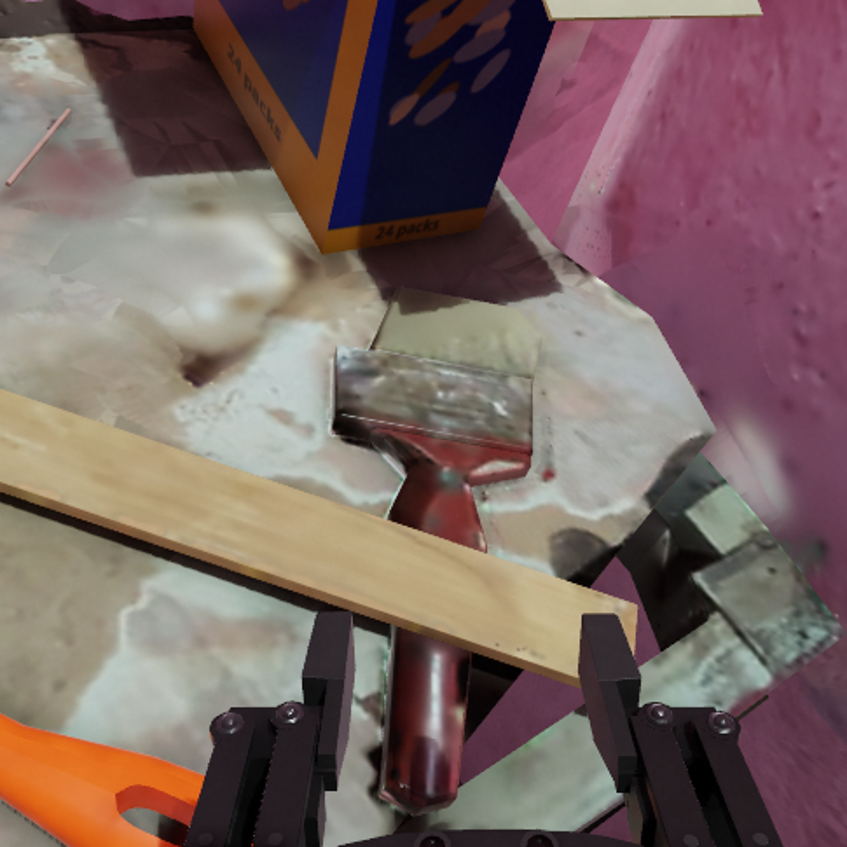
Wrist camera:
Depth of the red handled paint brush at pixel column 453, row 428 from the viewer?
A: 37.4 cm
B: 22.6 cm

A

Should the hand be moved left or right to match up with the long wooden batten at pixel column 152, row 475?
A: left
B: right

A

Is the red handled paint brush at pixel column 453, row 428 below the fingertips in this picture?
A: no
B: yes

A

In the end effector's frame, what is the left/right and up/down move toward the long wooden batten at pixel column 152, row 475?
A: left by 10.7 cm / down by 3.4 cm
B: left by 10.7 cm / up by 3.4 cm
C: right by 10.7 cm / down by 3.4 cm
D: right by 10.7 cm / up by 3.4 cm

A

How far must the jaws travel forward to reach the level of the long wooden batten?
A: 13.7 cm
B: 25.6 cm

A

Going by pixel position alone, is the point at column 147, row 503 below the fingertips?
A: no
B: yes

A

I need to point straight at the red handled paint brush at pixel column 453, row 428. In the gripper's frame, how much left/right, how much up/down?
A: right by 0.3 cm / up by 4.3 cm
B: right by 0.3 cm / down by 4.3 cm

B

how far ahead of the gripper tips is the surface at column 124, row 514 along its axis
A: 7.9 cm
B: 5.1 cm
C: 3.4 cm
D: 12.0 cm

D

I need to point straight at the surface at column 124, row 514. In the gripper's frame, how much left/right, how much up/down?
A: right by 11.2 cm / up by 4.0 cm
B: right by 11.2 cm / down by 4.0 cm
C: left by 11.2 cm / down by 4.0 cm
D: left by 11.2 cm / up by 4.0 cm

C

